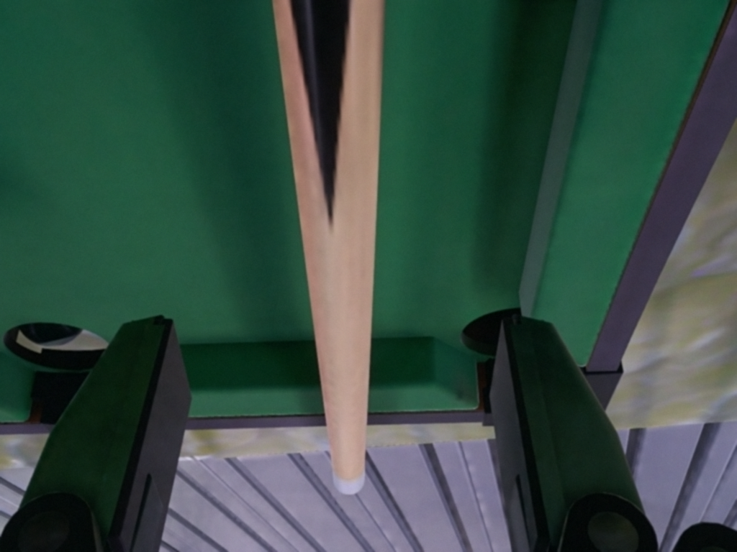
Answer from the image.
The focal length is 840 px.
Q: How much further from the camera does the spot at x=256, y=172 appear to be than the spot at x=341, y=1?
A: 8.4 centimetres behind.
Q: What's the range from the camera to the wooden cue stick located at x=332, y=203?
A: 15.1 centimetres or so.
Q: How far away from the viewer does the spot at x=355, y=154 sit?
A: The spot at x=355, y=154 sits about 14.1 centimetres away.
Q: How far is the spot at x=333, y=375 from where the picture was taken?
A: About 21.7 centimetres from the camera.
Q: Give me the range from the camera to the spot at x=554, y=420.
A: Roughly 11.1 centimetres.
Q: Which of these is closer to the viewer: the spot at x=718, y=150 or the spot at x=107, y=521?
A: The nearer one is the spot at x=107, y=521.
